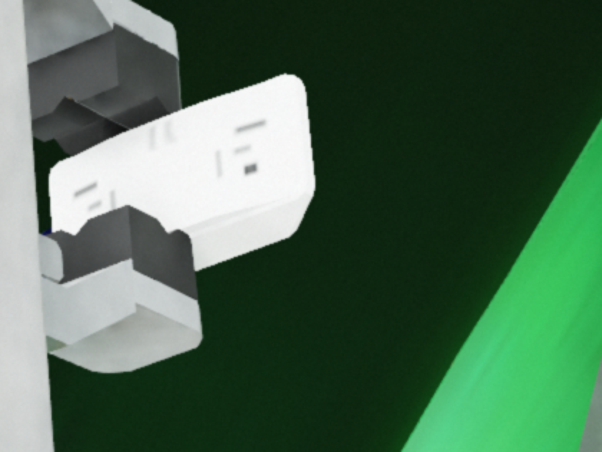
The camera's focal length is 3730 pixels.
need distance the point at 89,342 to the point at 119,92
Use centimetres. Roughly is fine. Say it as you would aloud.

Three centimetres

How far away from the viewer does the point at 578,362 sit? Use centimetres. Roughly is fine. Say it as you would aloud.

Fifty-eight centimetres

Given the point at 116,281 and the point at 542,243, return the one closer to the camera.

The point at 116,281

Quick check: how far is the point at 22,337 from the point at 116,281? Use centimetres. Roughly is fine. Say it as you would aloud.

Four centimetres

